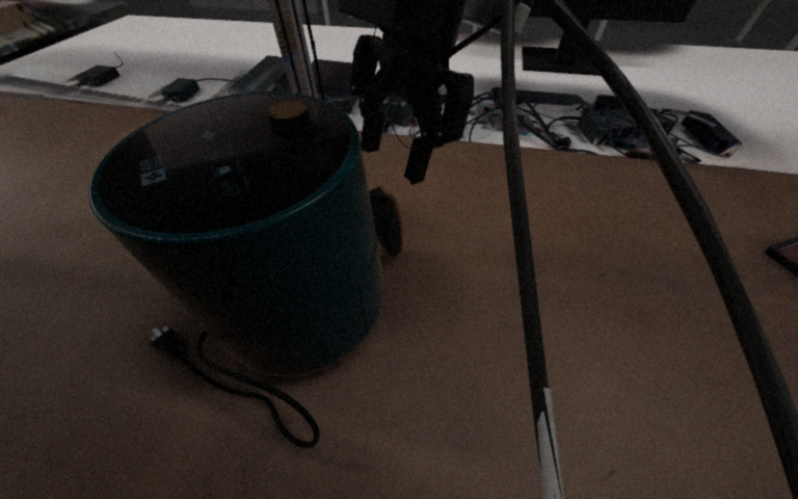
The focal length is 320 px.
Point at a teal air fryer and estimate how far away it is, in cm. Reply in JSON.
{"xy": [207, 197], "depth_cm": 22.5}
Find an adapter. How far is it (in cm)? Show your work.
Location: (180, 87)
Opposite edges: (169, 98), (195, 80)
Size in the image = √((195 - 169)² + (98 - 80)²) = 32 px
Physical size ≈ 8.9 cm
Distance from the camera = focal length · physical size / size in the image = 320 · 8.9 / 32 = 89.0 cm
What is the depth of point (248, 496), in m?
0.321
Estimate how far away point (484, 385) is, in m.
0.386
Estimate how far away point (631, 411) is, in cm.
36.5
